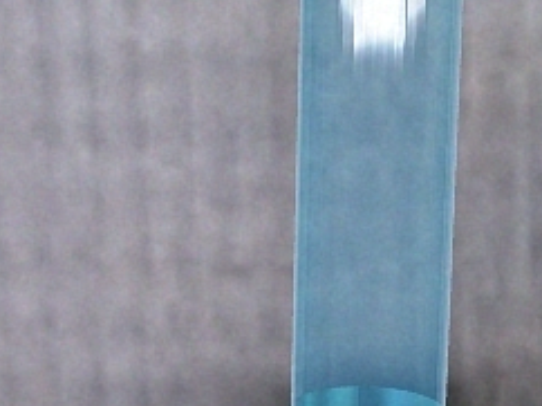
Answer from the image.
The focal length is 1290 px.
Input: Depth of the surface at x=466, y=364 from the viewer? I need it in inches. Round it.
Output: 9 in
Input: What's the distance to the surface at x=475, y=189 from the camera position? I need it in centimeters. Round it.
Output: 22 cm
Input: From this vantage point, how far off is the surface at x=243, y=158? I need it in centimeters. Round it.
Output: 22 cm
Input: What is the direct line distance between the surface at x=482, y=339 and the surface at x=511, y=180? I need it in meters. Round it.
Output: 0.03 m
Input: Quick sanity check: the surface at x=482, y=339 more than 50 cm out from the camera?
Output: no
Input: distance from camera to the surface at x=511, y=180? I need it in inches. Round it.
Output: 9 in
